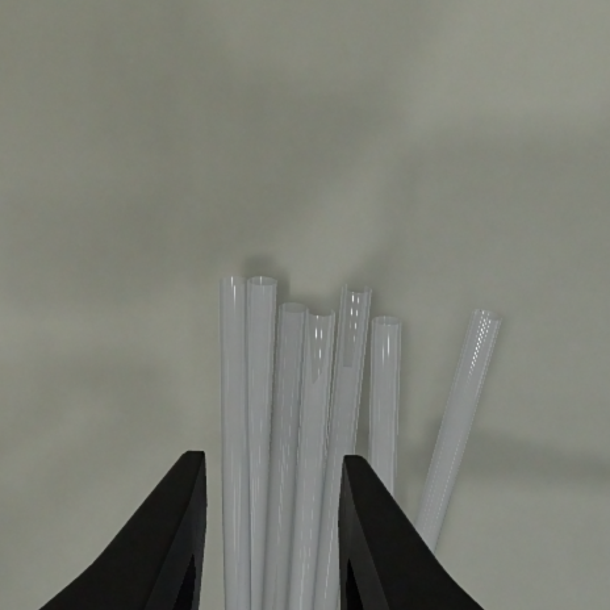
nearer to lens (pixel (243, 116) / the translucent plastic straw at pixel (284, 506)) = pixel (243, 116)
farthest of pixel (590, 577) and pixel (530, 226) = pixel (590, 577)
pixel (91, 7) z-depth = 12 cm
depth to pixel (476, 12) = 12 cm
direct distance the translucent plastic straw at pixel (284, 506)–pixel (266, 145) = 7 cm
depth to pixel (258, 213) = 13 cm
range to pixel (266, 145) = 13 cm
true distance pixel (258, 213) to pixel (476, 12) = 5 cm
